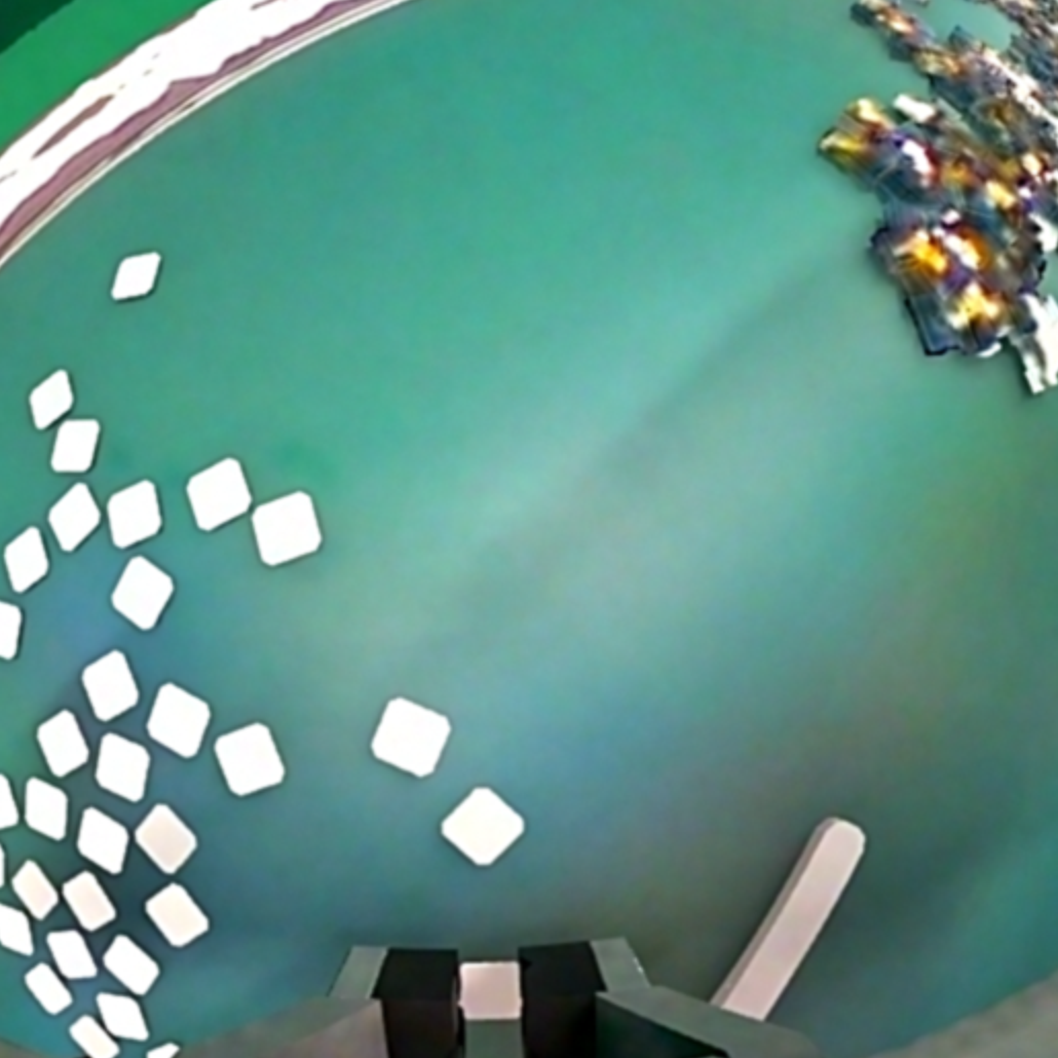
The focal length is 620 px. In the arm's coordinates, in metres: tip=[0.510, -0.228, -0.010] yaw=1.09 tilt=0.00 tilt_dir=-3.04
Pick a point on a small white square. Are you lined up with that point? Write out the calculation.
Small white square: pixel (183, 730)
Going straight down, the gripper lands at: (491, 957)
Offset right in the image ≈ -0.047 m
Offset up in the image ≈ 0.038 m
Image right, in the arm's axes = (cos(yaw), sin(yaw)) = (cos(1.09), sin(1.09)) = (0.462, 0.887)
Image up, in the arm's axes = (-sin(yaw), cos(yaw)) = (-0.887, 0.462)
Move = offset right × image right + offset up × image up = -0.047 × (0.462, 0.887) + 0.038 × (-0.887, 0.462) = (-0.055, -0.024) m
Target = tip + move = (0.510, -0.228) + (-0.055, -0.024) = (0.455, -0.252) m
Distance to move = √((-0.055)² + (-0.024)²) = 0.060 m
Lined up (within 0.02 m)? 0.060 ≥ 0.02, so no
